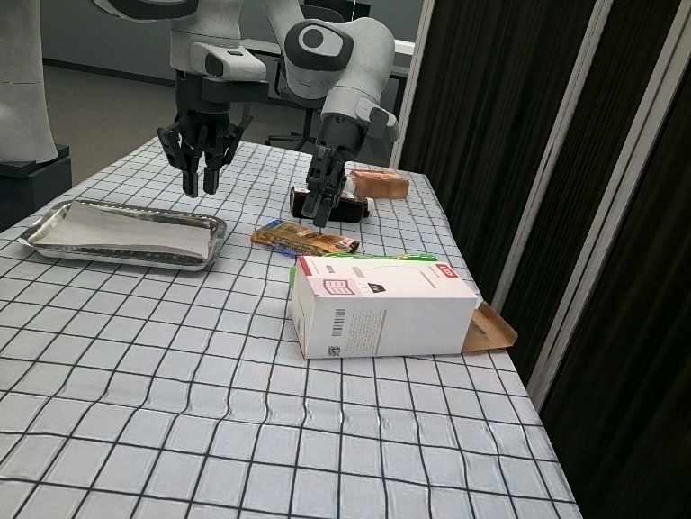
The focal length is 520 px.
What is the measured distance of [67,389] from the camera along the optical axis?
0.480m

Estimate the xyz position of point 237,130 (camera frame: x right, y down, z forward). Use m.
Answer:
(-0.160, -0.190, 0.767)

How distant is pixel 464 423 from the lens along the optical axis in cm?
53.1

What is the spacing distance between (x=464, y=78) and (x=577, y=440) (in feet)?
3.273

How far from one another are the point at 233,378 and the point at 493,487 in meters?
0.269

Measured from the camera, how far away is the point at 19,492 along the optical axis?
381mm

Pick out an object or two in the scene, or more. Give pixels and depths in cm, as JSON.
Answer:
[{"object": "white sheet", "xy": [80, 223], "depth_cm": 77.9}, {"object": "white lamp box", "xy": [345, 314], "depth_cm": 56.8}]

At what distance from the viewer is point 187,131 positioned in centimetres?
70.0

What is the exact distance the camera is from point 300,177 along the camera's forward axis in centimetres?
120.4

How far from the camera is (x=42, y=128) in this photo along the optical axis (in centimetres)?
96.6

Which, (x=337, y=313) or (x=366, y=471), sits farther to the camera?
(x=337, y=313)

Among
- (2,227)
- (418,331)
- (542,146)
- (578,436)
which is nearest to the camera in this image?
(418,331)

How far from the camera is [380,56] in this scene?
834 mm

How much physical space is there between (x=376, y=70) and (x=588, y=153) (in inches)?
22.17

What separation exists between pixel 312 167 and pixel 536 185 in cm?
87.0

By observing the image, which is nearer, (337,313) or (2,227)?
(337,313)

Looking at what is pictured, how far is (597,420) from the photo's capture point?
1.017 meters

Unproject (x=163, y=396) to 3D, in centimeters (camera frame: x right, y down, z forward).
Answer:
(-17.3, 13.0, 49.3)
